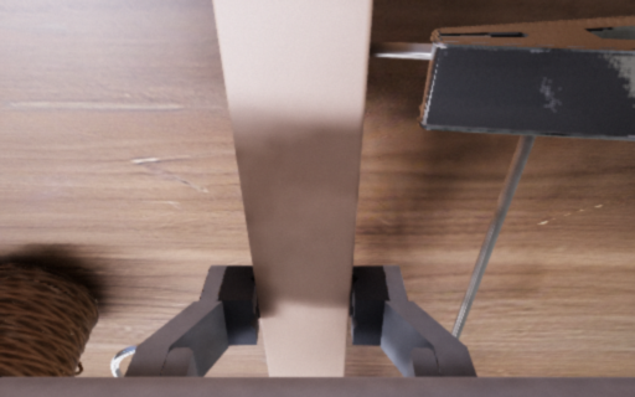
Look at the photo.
The camera sees point x=531, y=383 at a depth of 0.092 m.
The light brown bar at x=310, y=49 lies at roughly 0.083 m from the camera.
The direct distance between the light brown bar at x=310, y=49 and point x=479, y=210 works out to 0.172 m.
Point x=532, y=51 and point x=620, y=315 sit about 0.285 m from each other.
Measured from the camera, point x=532, y=51 is 0.079 m away.
